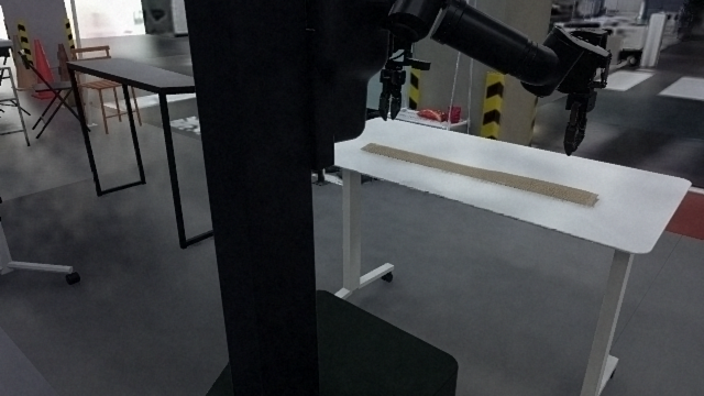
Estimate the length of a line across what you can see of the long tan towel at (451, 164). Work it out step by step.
Actual size ≈ 77.4 cm
Edge pixels: (367, 144), (598, 201)
Apparent size = √((598 − 367)² + (201 − 144)²) = 238 px
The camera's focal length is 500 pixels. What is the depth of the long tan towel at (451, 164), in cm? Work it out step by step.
Depth = focal length × actual size ÷ apparent size = 500 × 77.4 ÷ 238 = 162.6 cm
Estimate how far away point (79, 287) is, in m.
2.416
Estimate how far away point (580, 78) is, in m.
1.071
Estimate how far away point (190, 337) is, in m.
2.077
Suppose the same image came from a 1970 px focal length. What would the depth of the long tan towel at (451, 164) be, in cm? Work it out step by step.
Depth = focal length × actual size ÷ apparent size = 1970 × 77.4 ÷ 238 = 640.7 cm
